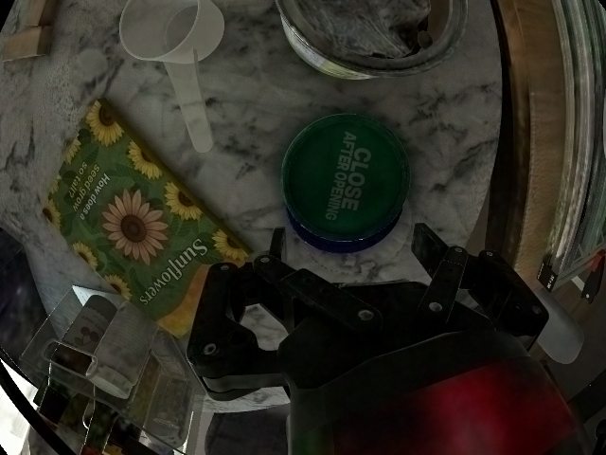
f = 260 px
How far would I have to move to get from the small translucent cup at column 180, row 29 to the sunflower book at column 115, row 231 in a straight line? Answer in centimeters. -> ~16.1 cm
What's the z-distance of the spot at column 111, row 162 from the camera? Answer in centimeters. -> ~14.8 cm
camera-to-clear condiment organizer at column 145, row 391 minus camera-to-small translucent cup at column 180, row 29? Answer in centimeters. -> ~6.5 cm
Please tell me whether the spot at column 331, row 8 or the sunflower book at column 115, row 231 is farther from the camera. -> the sunflower book at column 115, row 231
